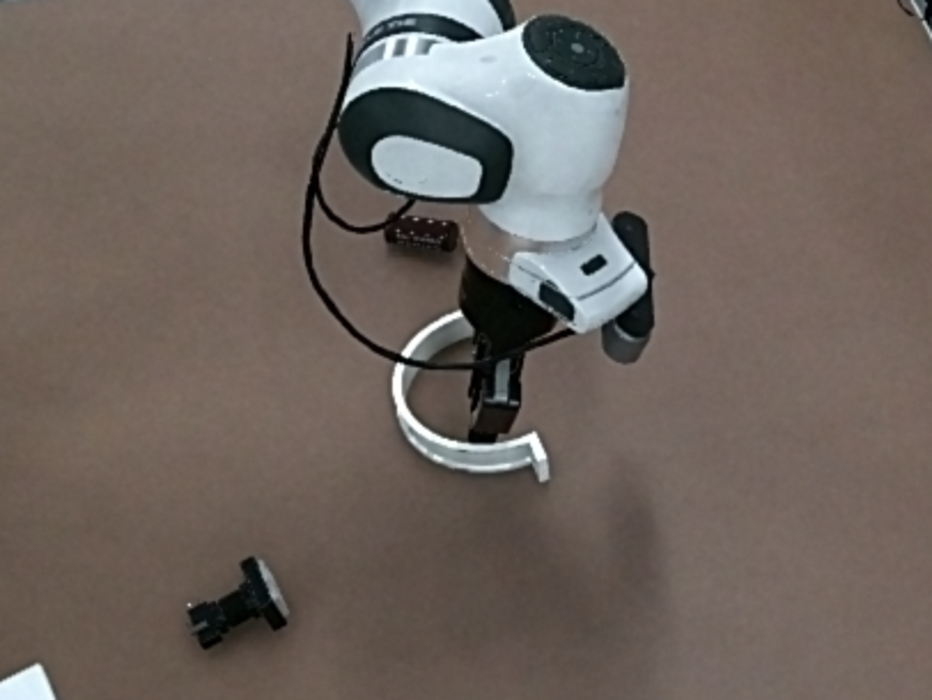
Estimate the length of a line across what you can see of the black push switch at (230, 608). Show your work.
Actual size ~ 7.0 cm
Edge pixels: (188, 630), (277, 586)
Apparent size = sqrt((277 - 188)**2 + (630 - 586)**2) = 99 px
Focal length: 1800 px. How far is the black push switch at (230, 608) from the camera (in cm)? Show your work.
Depth = focal length * actual size / apparent size = 1800 * 7.0 / 99 = 127.3 cm
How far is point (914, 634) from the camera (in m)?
1.282
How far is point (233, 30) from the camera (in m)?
1.837
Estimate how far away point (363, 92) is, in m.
1.119
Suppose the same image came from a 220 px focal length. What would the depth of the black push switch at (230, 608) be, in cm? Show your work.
Depth = focal length * actual size / apparent size = 220 * 7.0 / 99 = 15.6 cm
